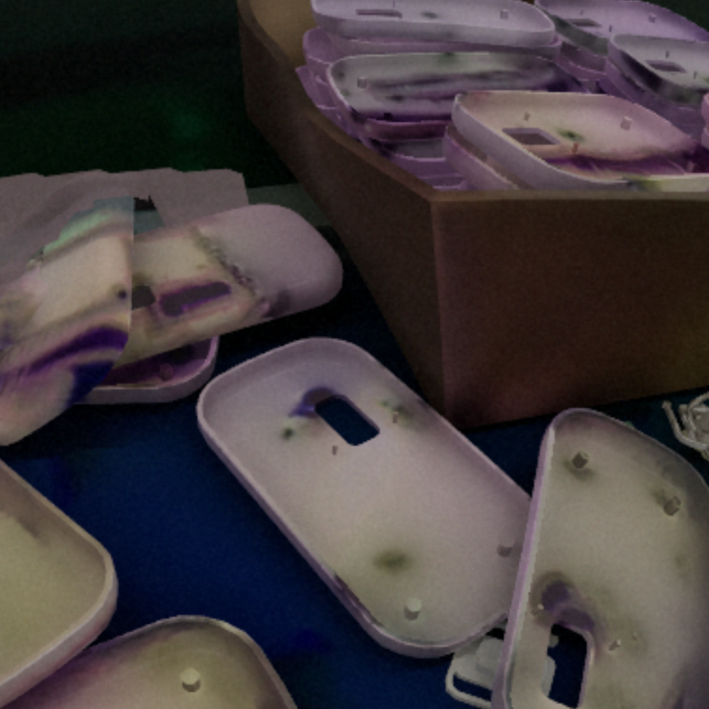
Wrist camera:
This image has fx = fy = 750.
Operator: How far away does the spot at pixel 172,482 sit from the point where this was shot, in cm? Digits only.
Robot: 16.4
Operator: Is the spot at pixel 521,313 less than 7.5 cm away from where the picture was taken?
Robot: No.
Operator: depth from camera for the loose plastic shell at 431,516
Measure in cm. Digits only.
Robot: 15.9
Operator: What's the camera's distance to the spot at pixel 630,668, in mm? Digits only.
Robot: 130
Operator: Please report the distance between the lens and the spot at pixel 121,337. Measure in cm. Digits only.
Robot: 15.9
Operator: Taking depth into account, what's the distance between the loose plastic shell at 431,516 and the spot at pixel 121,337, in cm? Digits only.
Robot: 7.8
